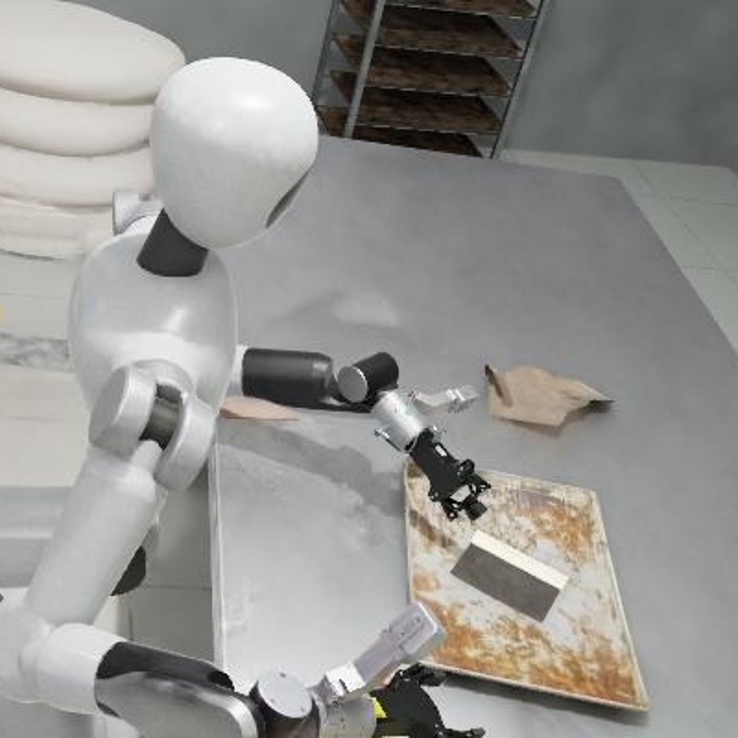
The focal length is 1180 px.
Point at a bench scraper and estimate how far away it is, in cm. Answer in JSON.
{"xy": [500, 569], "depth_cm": 175.7}
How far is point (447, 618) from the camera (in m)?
1.660
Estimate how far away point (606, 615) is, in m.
1.720
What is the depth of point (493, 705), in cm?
154.9
